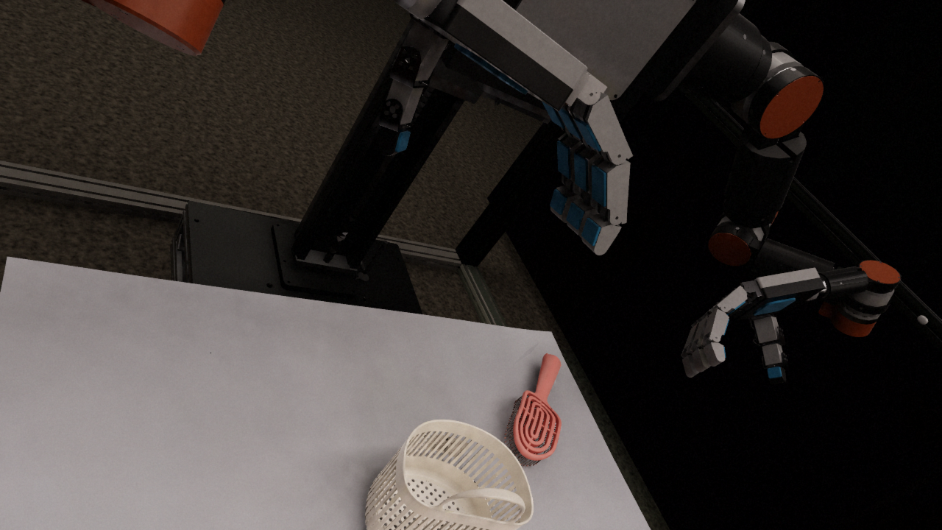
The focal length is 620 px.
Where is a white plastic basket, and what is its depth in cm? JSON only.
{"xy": [469, 494], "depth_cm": 58.1}
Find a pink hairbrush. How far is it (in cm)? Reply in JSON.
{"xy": [527, 438], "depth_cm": 84.9}
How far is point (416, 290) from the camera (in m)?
2.165
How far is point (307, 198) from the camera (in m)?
2.192
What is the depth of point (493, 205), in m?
2.279
